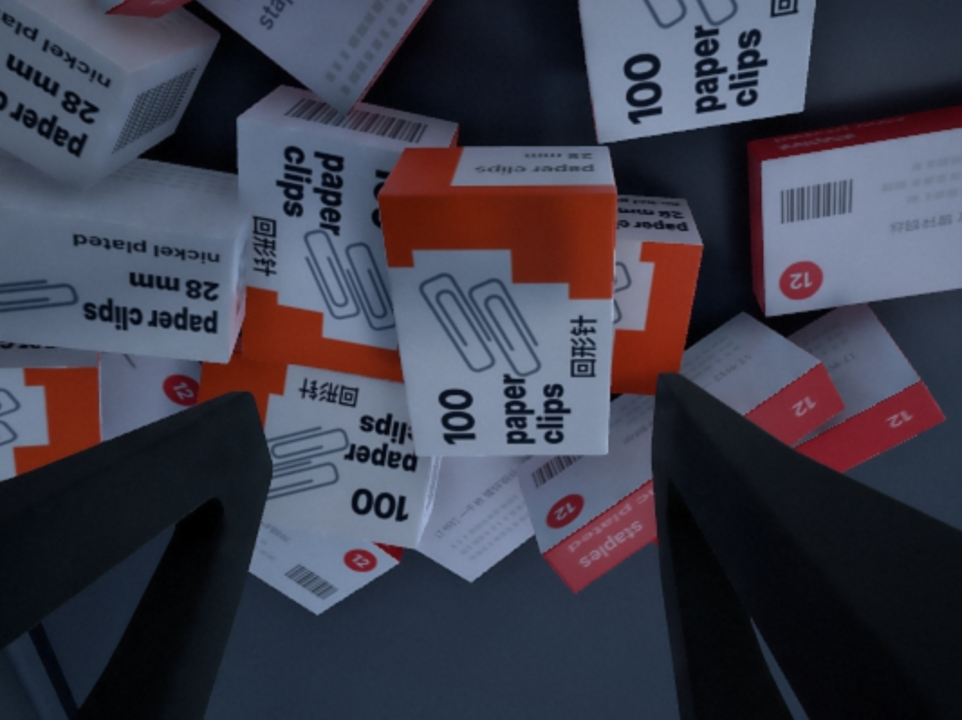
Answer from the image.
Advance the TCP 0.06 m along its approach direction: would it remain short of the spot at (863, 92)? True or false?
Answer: true
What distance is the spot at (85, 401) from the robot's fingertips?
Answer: approximately 0.095 m
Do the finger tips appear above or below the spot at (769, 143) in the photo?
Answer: below
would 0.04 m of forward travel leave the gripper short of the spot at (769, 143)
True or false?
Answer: true
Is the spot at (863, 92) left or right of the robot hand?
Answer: right
